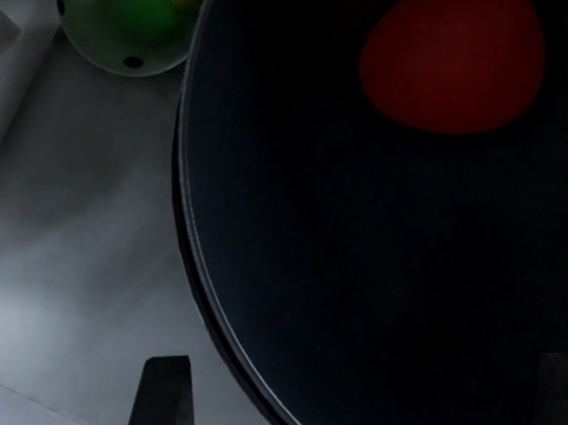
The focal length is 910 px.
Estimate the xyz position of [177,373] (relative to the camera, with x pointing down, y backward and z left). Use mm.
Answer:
(22, -122, 14)

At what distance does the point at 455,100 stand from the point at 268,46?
4.8cm

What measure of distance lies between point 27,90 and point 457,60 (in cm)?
11.5

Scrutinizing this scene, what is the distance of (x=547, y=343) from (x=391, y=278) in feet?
0.143

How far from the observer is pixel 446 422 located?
21.7 centimetres

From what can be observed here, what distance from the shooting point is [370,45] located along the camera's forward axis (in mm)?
228

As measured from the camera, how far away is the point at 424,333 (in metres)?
0.237

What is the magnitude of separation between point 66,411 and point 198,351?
39 millimetres

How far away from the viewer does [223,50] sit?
0.212 meters

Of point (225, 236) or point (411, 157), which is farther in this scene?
point (411, 157)

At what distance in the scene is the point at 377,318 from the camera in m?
0.235

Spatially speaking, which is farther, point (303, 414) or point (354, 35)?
point (354, 35)

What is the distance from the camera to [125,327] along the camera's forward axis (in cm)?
24.5

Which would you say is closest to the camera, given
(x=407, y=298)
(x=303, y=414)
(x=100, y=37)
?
(x=303, y=414)

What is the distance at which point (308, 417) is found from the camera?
7.61 inches

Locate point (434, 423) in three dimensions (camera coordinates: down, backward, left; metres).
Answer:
(0.051, -0.215, -0.036)

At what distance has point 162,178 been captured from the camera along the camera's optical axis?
9.73 inches

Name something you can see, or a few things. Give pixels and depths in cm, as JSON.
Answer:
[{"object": "toy strawberry", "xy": [491, 54], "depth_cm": 20.8}]
